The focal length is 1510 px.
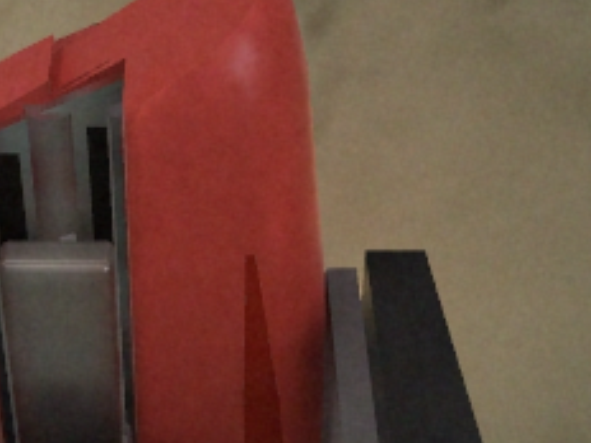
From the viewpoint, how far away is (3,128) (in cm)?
9.0

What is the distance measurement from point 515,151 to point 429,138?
0.025m

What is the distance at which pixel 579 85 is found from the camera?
0.379 metres

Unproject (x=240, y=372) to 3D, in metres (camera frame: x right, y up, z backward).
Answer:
(-0.004, -0.010, -0.096)

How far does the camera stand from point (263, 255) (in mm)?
90

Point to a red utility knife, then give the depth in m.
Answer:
(161, 192), 0.086 m

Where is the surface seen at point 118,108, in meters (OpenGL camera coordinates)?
(-0.010, 0.007, -0.087)

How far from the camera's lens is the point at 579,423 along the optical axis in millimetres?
345

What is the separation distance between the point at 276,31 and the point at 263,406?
27 mm

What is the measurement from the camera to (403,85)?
0.404m

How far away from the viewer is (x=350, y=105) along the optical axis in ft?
1.343

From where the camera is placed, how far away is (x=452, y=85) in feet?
1.300

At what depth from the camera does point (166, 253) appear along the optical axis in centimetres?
8.9
